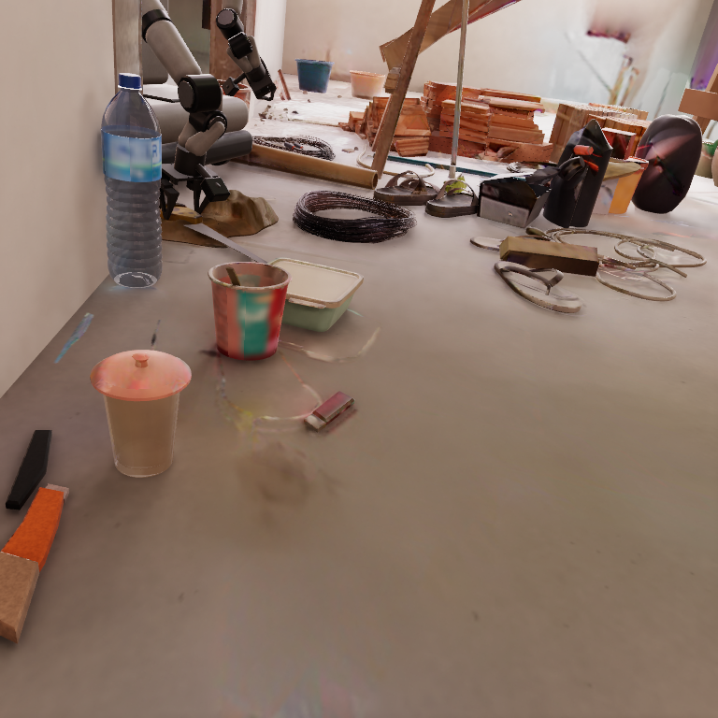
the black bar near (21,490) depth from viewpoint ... 58.2 centimeters
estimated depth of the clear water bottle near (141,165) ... 95.0 centimeters
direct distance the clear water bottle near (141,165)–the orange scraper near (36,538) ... 60.4 centimeters
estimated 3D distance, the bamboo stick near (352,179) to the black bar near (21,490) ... 147.8 centimeters
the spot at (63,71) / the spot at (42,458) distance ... 48.6 centimeters
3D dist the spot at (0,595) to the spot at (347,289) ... 64.8 centimeters
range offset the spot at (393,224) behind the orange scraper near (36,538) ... 91.4 centimeters
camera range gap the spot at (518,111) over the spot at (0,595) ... 226.9 centimeters
